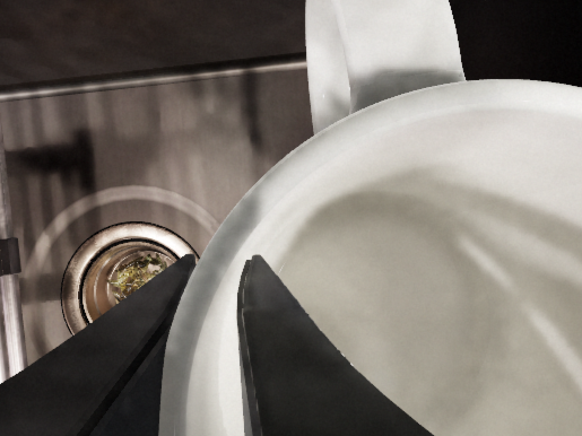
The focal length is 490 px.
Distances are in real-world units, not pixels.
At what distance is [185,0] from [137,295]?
228 millimetres

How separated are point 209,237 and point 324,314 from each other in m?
0.24

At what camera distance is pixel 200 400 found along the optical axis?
0.07 m

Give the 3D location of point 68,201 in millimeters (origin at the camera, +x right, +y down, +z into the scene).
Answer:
(-170, -12, 365)

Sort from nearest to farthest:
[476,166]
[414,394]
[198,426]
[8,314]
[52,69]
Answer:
[198,426] → [476,166] → [414,394] → [8,314] → [52,69]

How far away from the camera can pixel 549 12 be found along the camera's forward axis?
0.19 metres

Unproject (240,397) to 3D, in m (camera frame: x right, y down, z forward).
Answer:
(-0.012, 0.041, 0.111)

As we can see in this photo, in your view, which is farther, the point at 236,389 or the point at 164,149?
the point at 164,149

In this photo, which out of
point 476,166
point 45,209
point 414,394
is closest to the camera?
point 476,166

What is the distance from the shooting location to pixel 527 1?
207 millimetres

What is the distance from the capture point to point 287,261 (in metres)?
0.14

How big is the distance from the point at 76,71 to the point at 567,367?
34.5cm

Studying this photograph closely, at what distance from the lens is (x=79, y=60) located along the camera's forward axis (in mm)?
322

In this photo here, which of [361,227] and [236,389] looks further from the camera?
[361,227]

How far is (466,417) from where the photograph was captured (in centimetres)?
13.7

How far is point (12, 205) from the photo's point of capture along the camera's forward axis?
1.190 feet

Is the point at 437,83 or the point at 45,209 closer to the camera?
the point at 437,83

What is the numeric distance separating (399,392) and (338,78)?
0.09 meters

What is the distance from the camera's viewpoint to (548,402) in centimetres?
11.6

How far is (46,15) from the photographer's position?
9.94 inches

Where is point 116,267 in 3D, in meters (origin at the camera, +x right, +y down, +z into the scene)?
(-0.148, 0.042, 0.406)

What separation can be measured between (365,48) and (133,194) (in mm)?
324

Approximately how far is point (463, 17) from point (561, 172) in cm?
21.3
